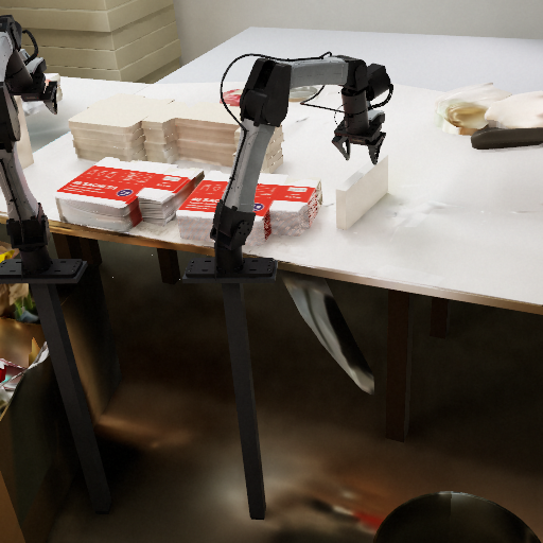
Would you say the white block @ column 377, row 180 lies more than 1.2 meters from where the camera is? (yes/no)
Yes

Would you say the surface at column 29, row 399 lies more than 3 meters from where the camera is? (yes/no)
No

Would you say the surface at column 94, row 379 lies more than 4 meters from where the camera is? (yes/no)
No

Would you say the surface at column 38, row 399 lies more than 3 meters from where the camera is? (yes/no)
No

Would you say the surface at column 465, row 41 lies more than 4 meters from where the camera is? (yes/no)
No

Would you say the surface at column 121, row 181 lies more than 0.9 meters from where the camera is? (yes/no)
Yes

